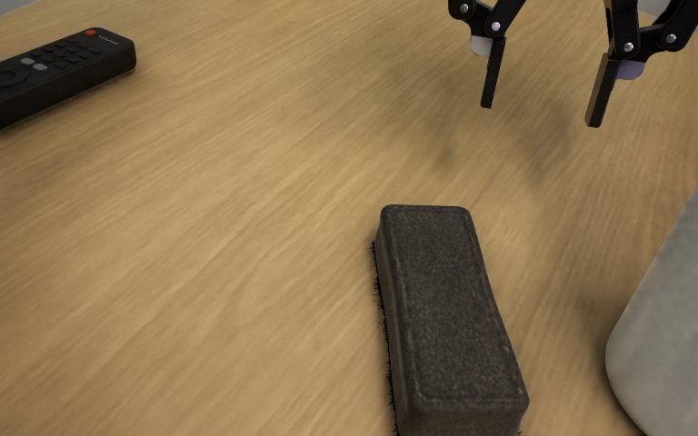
Operator: Between the point at (196,48) and the black remote control located at (97,61), what's closest to the camera? Tell me briefly.
Robot: Closer: the black remote control located at (97,61)
Operator: Estimate, in the real 3D scene, the distance from the black remote control located at (97,61) to the point at (196,48). Tell me briefly.
Robot: It comes to 9.7 cm.
Operator: How far is the dark grey whiteboard eraser located at (433,368) from where the picture was taken? Tell me briefly.
Robot: Roughly 24.8 cm from the viewpoint.
Operator: What is the distance between the camera and the point at (175,158)? Tell me briefly.
Robot: Looks like 39.1 cm.
Operator: The point at (48,75) is how far from the point at (62,250)? Tell me briefly.
Robot: They're about 15.4 cm apart.
Operator: Find the difference in distance from the camera, the point at (563,12) versus the point at (640,99). Tell me briefly.
Robot: Close to 13.8 cm.
Operator: between the point at (200,38) and the point at (62,250) which is further from camera
Tell me briefly.
Robot: Looks like the point at (200,38).
Operator: Report the point-to-point distance between the point at (563,12) and the dark grey whiteboard eraser located at (433,368). Tell me briefly.
Robot: Somewhere around 52.4 cm.
